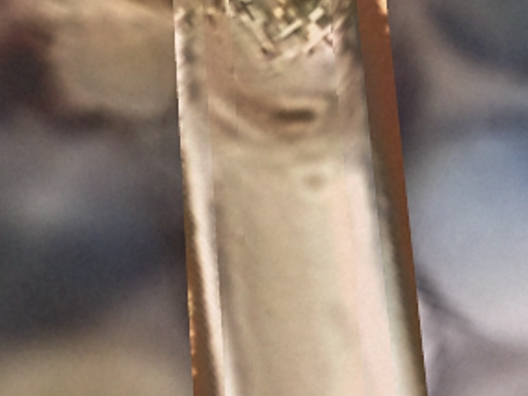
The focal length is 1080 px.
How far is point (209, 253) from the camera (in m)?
0.17
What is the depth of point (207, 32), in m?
0.18
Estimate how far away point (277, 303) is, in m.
0.18
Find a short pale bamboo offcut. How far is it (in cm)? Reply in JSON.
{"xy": [313, 118], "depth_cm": 18.6}
